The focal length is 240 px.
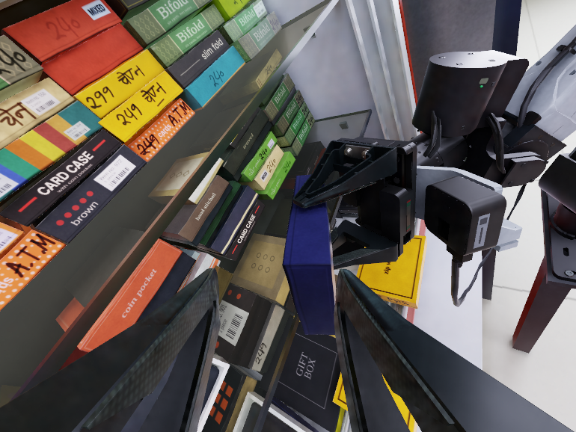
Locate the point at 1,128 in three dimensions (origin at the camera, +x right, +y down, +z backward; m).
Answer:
(-0.238, -0.074, -0.192)

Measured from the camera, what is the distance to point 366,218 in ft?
0.82

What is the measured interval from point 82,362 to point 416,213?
0.24 metres

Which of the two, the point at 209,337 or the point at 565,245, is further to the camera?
the point at 565,245

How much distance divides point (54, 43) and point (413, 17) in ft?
1.55

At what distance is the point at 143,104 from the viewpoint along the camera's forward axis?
270 millimetres

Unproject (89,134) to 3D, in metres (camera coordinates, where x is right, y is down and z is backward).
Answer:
(-0.201, -0.084, -0.235)

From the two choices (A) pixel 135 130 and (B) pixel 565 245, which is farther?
(B) pixel 565 245

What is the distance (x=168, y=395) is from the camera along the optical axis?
0.237ft

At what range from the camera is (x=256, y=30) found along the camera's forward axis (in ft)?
1.21

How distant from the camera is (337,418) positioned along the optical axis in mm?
380

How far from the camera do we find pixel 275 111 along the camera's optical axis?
449 mm

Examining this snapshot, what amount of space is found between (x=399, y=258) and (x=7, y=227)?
1.678 ft

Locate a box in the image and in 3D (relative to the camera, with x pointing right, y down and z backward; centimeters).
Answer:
(16, 167), at (-22.9, -4.2, -19.7)

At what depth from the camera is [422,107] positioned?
0.22 meters

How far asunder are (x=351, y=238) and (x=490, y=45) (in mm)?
393

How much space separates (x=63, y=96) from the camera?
222 mm
